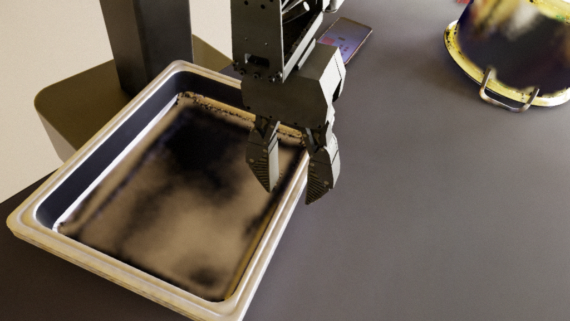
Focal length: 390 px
> How far does point <126, 203> lie from the point of view of this shot in cm? Reply in plain English.
It's 48.2 cm away.
> What's the camera's distance to point <259, 71> in cm? Reply in plain English.
Maybe 30.1 cm.
> How far off is point <47, 105> from whoever took this picture in cm? Reply in plain English.
It's roughly 109.2 cm from the lens.
> Tell me how far into the scene point <195, 116> sits, measured from the camera. (in cm) Reply in plain English.
Around 59.3 cm.
> I'm wondering how far point <195, 116> is from point <205, 246>. (in cm) Reply in plain English.
Estimated: 21.8 cm.
